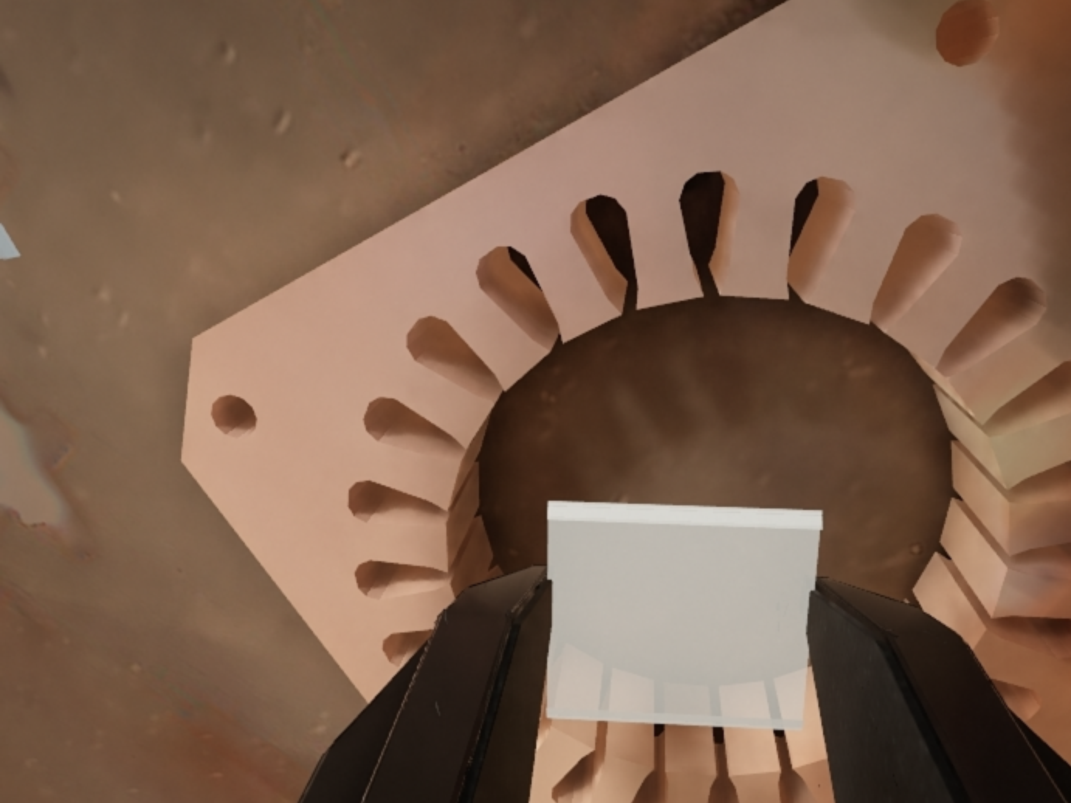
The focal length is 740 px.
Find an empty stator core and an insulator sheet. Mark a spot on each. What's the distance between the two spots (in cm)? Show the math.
Empty stator core: pixel (989, 96), depth ≈ 8.3 cm
Insulator sheet: pixel (643, 582), depth ≈ 10.0 cm
Gap across the image ≈ 6.9 cm
Depth gap = 10.0 − 8.3 = 1.7 cm
Total distance = √(gap across the image² + depth gap²) = √(6.9² + 1.7²) = 7.1 cm
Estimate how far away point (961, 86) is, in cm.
8.3
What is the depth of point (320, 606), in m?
0.12
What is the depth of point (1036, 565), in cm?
10.9
